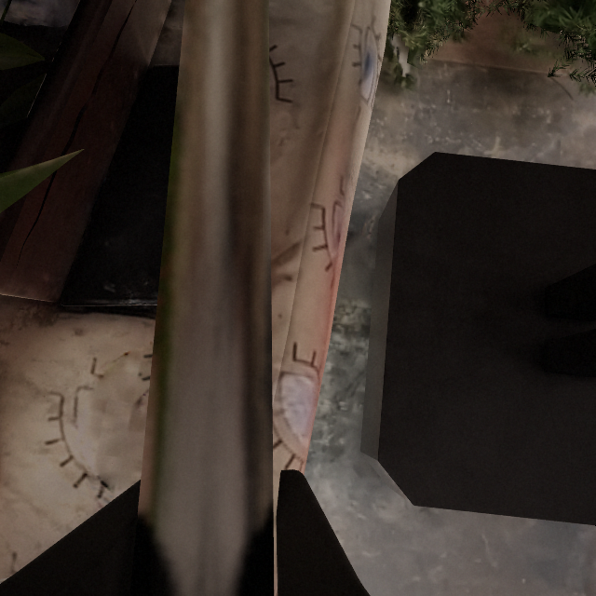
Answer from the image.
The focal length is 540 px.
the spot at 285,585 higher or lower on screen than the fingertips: Lower.
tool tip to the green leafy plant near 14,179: 6.4 cm.
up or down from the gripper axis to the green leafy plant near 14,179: Up.
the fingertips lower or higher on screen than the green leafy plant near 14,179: Lower.
